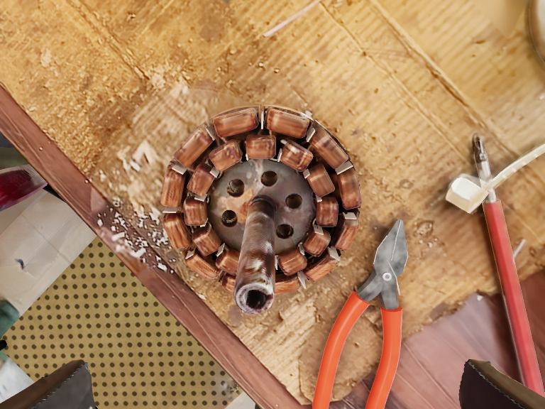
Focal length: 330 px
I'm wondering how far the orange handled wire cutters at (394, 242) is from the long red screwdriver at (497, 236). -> 7.3 centimetres.
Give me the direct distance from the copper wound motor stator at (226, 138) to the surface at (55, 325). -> 80.5 centimetres.
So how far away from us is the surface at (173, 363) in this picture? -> 74.9 centimetres.
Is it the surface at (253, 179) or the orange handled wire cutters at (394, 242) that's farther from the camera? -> The orange handled wire cutters at (394, 242).
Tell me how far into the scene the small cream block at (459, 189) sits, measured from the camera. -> 23.4 centimetres.
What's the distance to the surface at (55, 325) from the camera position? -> 76.4 centimetres.
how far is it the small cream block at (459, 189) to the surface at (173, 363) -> 72.9 centimetres.
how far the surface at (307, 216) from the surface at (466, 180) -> 11.7 centimetres.
